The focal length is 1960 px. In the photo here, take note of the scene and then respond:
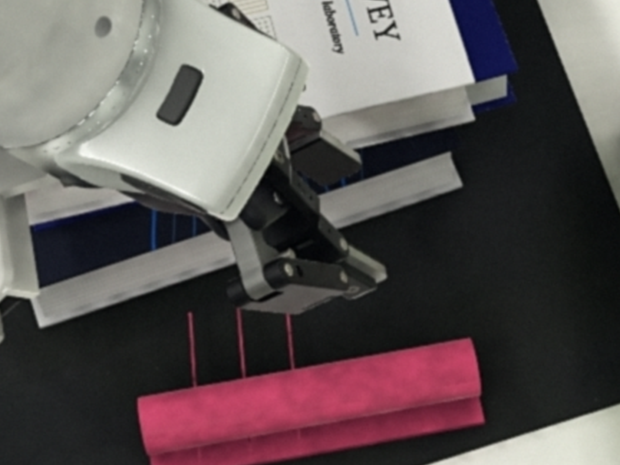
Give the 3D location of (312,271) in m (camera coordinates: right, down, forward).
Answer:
(0.001, 0.016, 0.790)

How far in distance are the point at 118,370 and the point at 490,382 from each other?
0.625ft

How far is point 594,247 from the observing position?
3.361 feet

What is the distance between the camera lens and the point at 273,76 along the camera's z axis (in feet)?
2.219

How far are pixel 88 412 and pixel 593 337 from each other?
0.260 metres

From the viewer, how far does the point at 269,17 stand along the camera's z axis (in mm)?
962

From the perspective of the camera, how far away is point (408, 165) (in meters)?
1.017

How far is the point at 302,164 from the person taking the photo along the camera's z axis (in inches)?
34.54

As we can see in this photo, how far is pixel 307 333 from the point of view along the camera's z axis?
1013 mm

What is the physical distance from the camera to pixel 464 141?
3.473 feet

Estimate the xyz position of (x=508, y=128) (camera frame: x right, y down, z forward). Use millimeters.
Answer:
(107, -56, 1060)

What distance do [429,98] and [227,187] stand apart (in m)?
0.292

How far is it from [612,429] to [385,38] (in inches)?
8.92

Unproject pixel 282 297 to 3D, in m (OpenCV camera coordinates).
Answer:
(-0.011, 0.026, 0.787)

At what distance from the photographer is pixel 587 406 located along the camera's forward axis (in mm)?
984

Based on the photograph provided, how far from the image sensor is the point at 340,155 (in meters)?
0.877
